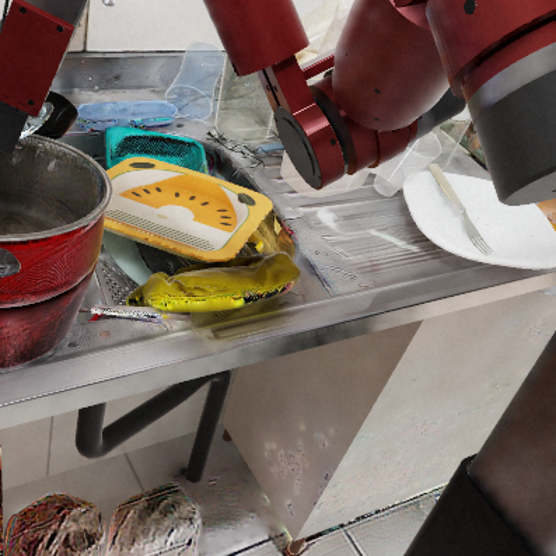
closer one (the yellow cloth seen at x=179, y=296, the orange kitchen board seen at x=149, y=198) - the yellow cloth
measured distance the orange kitchen board seen at x=149, y=198 to the light blue oval tray seen at x=93, y=119 - 14.9 cm
the yellow cloth seen at x=179, y=296 to the surface at x=272, y=137 straight line - 44.9 cm
the surface at x=388, y=135-to-surface at x=63, y=132 depth gap - 14.9 cm
viewer distance to the light blue oval tray seen at x=93, y=119 - 104.1 cm
